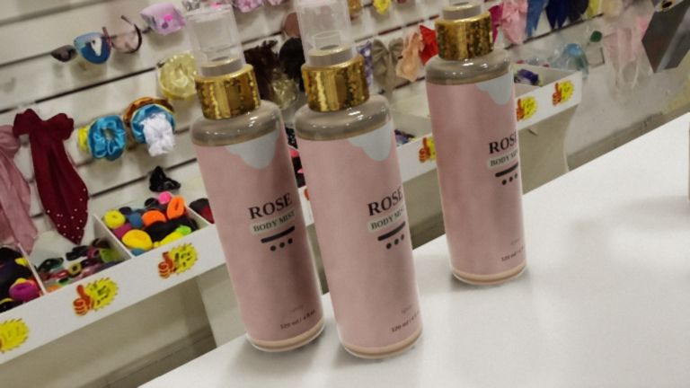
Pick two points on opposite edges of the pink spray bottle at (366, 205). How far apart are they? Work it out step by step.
Real span ≈ 4.1 cm
Endpoints: (312, 216), (404, 199)
Span in pixels = √((404 − 312)² + (216 − 199)²) = 94 px
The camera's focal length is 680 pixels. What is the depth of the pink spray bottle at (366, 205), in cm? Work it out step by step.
Distance = focal length × real span / span in pixels = 680 × 4.1 / 94 = 29.7 cm
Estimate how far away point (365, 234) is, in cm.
29.0
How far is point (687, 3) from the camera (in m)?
0.299
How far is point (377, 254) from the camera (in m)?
0.295
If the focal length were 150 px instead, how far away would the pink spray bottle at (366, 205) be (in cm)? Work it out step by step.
Distance = focal length × real span / span in pixels = 150 × 4.1 / 94 = 6.5 cm
